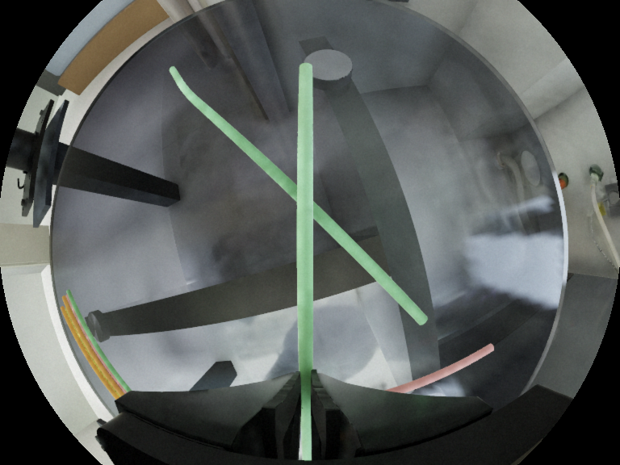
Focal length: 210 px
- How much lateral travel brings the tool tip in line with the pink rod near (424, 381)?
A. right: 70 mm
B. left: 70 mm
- A
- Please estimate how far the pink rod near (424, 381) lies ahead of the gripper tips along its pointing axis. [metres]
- 0.014 m
